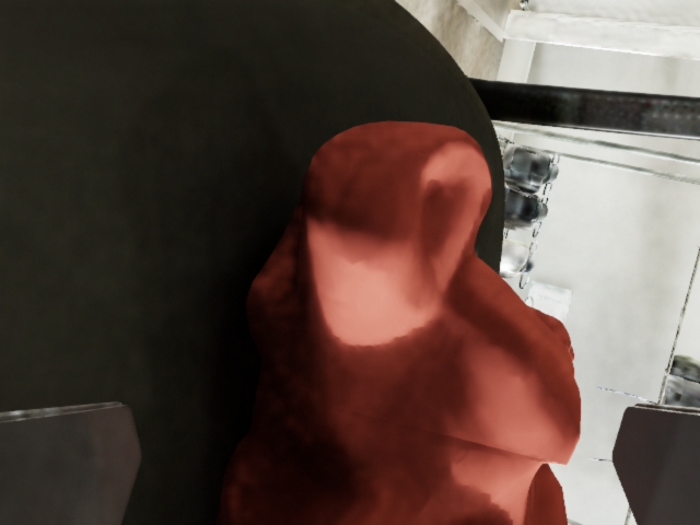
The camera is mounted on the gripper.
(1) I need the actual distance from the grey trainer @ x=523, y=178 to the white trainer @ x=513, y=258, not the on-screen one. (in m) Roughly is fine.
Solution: 0.20 m
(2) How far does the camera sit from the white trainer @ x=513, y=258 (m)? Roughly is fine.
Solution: 1.58 m
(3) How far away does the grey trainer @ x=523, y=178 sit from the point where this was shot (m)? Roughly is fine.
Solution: 1.65 m
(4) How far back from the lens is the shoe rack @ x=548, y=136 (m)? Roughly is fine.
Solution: 1.43 m
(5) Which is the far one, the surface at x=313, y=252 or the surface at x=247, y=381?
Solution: the surface at x=247, y=381
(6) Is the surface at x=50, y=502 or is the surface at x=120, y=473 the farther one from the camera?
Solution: the surface at x=120, y=473
